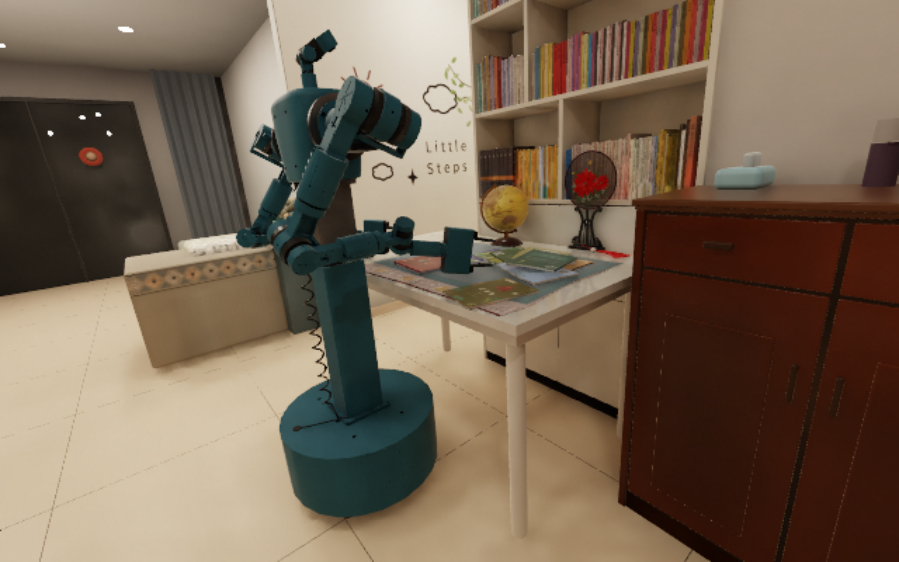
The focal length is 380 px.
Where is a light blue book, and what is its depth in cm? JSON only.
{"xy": [533, 280], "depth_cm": 117.6}
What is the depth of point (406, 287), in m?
1.249
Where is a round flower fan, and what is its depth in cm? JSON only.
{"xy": [594, 190], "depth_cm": 150.3}
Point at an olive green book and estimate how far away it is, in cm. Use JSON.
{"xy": [462, 294], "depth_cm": 111.1}
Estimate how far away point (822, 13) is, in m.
0.966
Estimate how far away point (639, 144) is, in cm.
137.3
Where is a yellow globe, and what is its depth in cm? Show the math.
Pixel: (497, 208)
Opposite edges: (498, 245), (508, 185)
Span in pixels = √((508 − 498)² + (245 − 185)²) = 61 px
Actual span ≈ 27.4 cm
Depth = focal length × actual span ÷ span in pixels = 380 × 27.4 ÷ 61 = 170.7 cm
